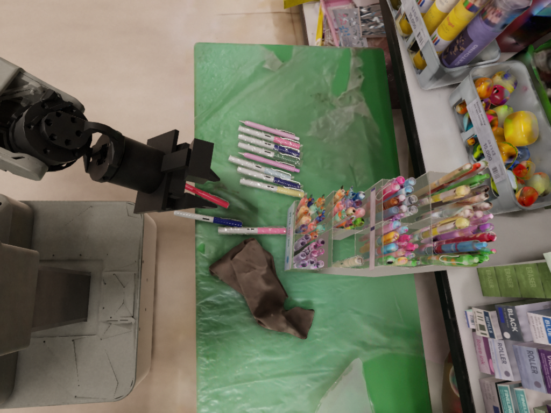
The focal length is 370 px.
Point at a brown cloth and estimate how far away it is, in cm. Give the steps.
Position in the image: (246, 261)
Endpoints: (228, 251), (307, 334)
Apparent size = sqrt((307 - 228)**2 + (334 - 251)**2) = 115 px
Real size ~ 22.5 cm
Depth = focal length * real size / apparent size = 370 * 22.5 / 115 = 72.4 cm
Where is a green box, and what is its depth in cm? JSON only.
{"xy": [511, 289], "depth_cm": 56.0}
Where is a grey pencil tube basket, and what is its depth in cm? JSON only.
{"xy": [446, 75], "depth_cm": 64.4}
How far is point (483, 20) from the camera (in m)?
0.557
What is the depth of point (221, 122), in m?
0.804
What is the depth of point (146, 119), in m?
1.306
